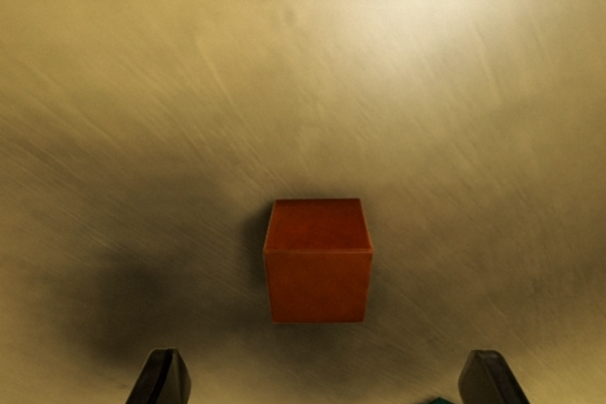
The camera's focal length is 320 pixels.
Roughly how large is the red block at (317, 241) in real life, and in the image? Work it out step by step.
Real span ≈ 5.3 cm
Edges: (317, 198), (319, 322)
Span in pixels = sqrt((319 - 317)^2 + (322 - 198)^2) = 124 px
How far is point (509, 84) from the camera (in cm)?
11.8
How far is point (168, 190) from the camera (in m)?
0.141
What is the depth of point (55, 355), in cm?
20.7
